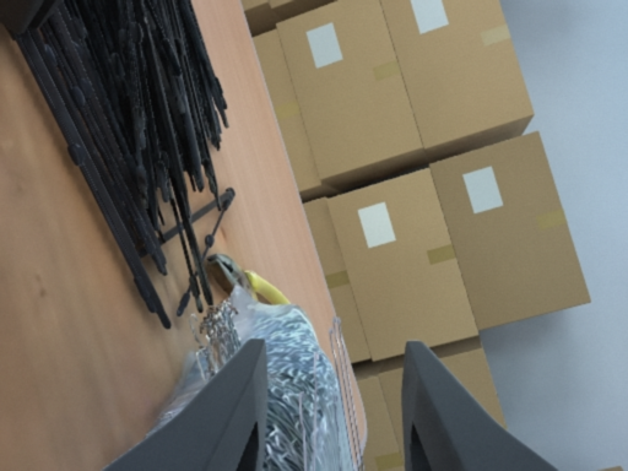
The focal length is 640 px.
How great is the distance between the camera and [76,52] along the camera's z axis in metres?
0.328

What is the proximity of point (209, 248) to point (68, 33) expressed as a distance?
17.4cm

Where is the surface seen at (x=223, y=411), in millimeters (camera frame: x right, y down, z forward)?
(-12, 23, 84)

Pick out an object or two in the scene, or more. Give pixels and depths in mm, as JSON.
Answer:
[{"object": "rib", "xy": [77, 41], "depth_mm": 332}, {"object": "thin black rod", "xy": [209, 174], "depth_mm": 402}, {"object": "long black rod", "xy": [141, 279], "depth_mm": 334}]

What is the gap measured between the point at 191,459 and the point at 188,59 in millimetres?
372

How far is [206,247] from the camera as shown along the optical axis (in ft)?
1.464

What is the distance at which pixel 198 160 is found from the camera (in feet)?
1.278

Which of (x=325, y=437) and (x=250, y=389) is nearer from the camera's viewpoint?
(x=250, y=389)

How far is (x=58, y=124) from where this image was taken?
0.997 ft

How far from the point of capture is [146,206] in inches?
13.51

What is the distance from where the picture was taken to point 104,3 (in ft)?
1.155

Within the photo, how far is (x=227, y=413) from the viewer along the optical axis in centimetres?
8.3

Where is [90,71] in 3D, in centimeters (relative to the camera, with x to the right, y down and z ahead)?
(-11.8, -8.6, 33.6)

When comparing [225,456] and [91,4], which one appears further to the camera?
[91,4]

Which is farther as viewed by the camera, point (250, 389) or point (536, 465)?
point (250, 389)

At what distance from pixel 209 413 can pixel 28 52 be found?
26.2 centimetres

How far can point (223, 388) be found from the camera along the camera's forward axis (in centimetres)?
9.1
